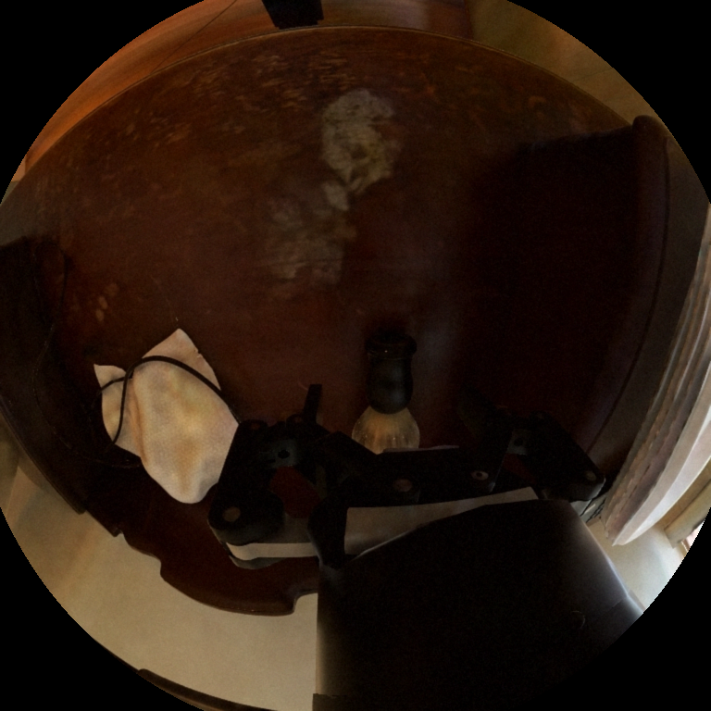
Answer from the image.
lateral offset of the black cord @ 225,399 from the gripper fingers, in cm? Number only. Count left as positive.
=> +12.7
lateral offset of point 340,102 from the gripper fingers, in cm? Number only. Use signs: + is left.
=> +3.3
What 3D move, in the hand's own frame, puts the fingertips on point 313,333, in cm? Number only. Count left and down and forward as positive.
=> [+5.3, -2.9, +3.8]
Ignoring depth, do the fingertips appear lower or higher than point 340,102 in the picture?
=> lower
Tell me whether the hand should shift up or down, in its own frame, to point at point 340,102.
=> up
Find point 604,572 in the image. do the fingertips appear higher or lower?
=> higher
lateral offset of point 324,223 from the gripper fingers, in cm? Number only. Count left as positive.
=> +4.3
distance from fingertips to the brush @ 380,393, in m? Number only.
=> 0.010
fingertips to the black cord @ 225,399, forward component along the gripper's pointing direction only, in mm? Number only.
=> 21
